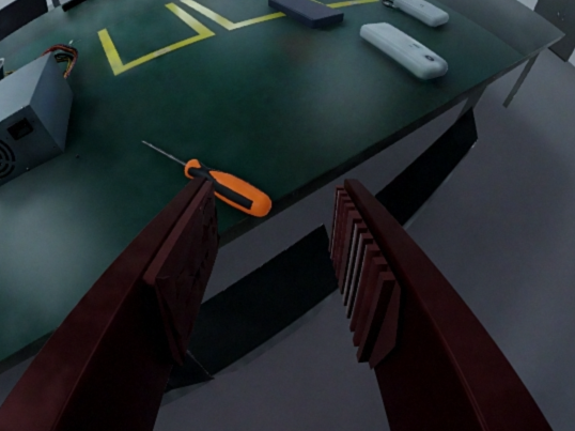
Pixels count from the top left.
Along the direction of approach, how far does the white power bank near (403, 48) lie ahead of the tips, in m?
0.363 metres.
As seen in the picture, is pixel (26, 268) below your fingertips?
Yes.
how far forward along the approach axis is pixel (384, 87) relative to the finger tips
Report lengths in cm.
31.8 centimetres.
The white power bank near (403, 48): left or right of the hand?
Right.
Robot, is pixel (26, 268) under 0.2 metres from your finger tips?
No.
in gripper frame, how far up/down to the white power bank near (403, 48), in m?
0.108 metres up.
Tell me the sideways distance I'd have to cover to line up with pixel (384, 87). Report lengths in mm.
146 millimetres right.
